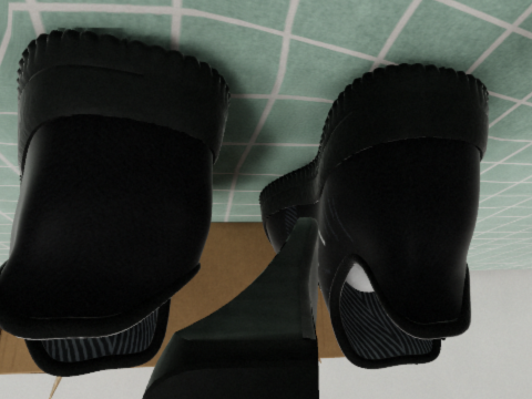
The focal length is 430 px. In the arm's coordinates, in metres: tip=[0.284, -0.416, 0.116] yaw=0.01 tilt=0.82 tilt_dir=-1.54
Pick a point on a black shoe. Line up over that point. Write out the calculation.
Black shoe: at (385, 152)
Going straight down, the gripper lands at: (436, 16)
Gap right in the picture ≈ -0.018 m
Gap up in the picture ≈ -0.040 m
Picture right, in the arm's axes = (cos(yaw), sin(yaw)) = (cos(0.01), sin(0.01)) = (1.000, 0.010)
Picture up, in the arm's axes = (-sin(yaw), cos(yaw)) = (-0.010, 1.000)
Move = gap right × picture right + gap up × picture up = -0.018 × (1.000, 0.010) + (-0.040) × (-0.010, 1.000) = (-0.018, -0.040) m
Goal = tip + move = (0.284, -0.416) + (-0.018, -0.040) = (0.266, -0.456) m
Length of the move = √((-0.018)² + (-0.040)²) = 0.044 m
Lined up before moving (within 0.02 m)? 0.044 ≥ 0.02, so no
